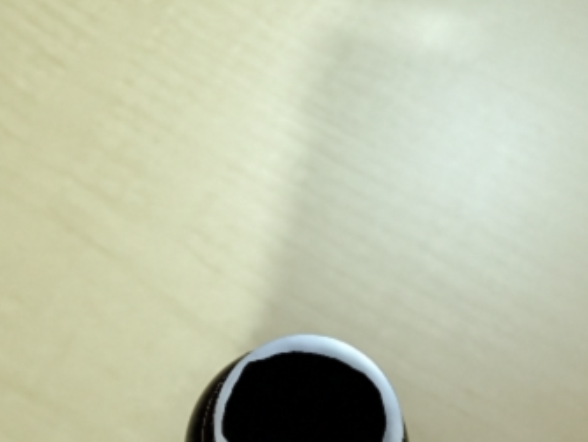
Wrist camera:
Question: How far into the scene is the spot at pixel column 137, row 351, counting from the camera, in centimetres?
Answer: 34.9 centimetres

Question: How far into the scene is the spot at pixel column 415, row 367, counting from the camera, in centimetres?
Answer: 35.4 centimetres

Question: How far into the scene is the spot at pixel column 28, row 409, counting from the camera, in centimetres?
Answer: 34.1 centimetres

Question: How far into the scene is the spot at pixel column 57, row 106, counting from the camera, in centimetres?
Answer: 37.3 centimetres

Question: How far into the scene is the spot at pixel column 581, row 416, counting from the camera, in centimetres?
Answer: 35.3 centimetres

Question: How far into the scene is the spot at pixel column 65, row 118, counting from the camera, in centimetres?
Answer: 37.2 centimetres

